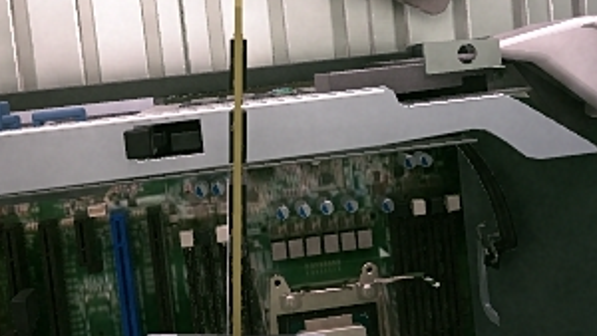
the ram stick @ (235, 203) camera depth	7.5 centimeters
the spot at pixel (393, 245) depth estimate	30.9 centimeters
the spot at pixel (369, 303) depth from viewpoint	31.7 centimeters
